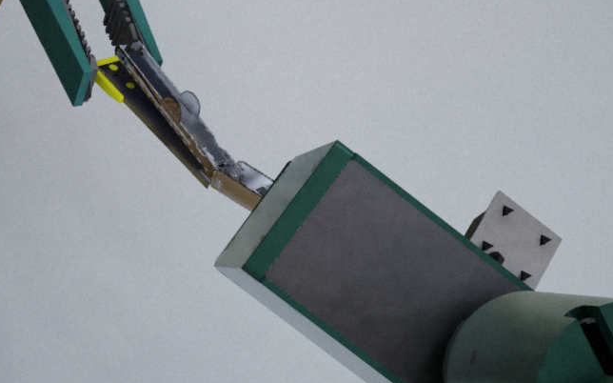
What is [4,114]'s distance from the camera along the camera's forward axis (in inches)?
38.62

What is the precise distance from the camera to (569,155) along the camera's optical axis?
41.57 inches

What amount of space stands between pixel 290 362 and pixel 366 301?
43.9cm

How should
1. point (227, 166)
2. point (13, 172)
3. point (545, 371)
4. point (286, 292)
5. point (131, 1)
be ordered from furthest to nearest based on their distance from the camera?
point (13, 172), point (131, 1), point (227, 166), point (286, 292), point (545, 371)

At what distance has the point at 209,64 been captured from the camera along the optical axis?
105.9 cm

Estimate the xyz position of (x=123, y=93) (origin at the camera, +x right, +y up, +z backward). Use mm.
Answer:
(-79, 42, -696)

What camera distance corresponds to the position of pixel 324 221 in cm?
43.3

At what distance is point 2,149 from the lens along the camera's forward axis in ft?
3.14

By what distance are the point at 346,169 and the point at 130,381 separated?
16.86 inches

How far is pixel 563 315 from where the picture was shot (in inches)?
13.79

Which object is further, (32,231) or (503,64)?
(503,64)

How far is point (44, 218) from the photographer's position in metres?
0.92

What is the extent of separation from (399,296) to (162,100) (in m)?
0.27

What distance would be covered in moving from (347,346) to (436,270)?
0.104ft

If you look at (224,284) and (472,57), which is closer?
(224,284)

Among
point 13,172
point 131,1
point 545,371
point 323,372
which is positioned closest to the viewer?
point 545,371

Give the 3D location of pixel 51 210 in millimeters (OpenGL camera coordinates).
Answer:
(-146, -11, -925)

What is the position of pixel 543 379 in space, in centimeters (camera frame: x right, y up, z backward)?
(5.0, -4.0, -33.9)

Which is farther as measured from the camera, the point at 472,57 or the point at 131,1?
the point at 472,57

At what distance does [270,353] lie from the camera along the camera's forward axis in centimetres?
87.0

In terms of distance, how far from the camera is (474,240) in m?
0.52

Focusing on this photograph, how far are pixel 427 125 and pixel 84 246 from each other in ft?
0.86

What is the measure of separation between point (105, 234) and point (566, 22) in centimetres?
43.0
